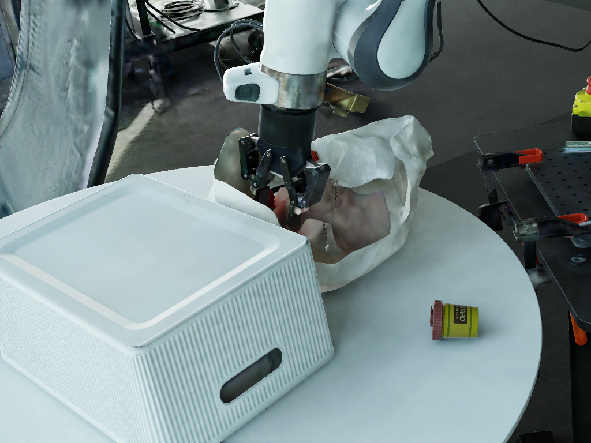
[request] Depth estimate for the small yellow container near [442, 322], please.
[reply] 115.6 cm from the camera.
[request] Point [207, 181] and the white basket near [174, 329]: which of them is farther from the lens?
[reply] Point [207, 181] is the farther one.
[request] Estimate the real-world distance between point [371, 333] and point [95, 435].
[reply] Somewhere around 36.0 cm.
